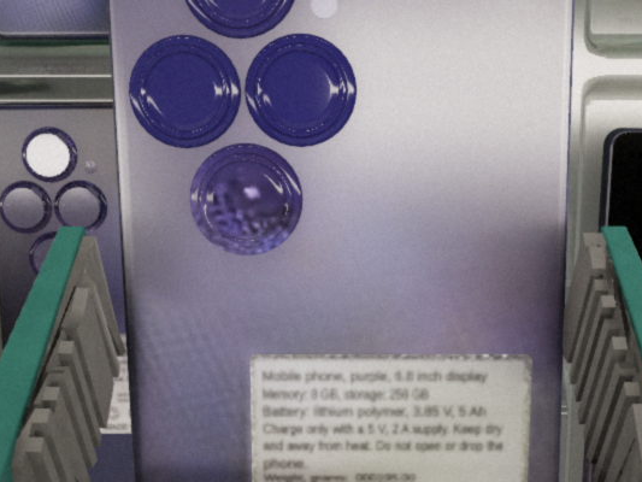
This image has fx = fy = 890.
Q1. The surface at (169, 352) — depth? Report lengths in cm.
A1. roughly 16.0 cm

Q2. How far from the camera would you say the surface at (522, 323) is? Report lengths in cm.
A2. roughly 15.8 cm

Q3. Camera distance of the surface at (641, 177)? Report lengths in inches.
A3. roughly 12.3 in

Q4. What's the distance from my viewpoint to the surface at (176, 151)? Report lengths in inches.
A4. roughly 6.1 in

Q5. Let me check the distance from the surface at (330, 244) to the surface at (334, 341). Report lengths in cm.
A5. roughly 1.8 cm

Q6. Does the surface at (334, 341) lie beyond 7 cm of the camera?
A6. yes

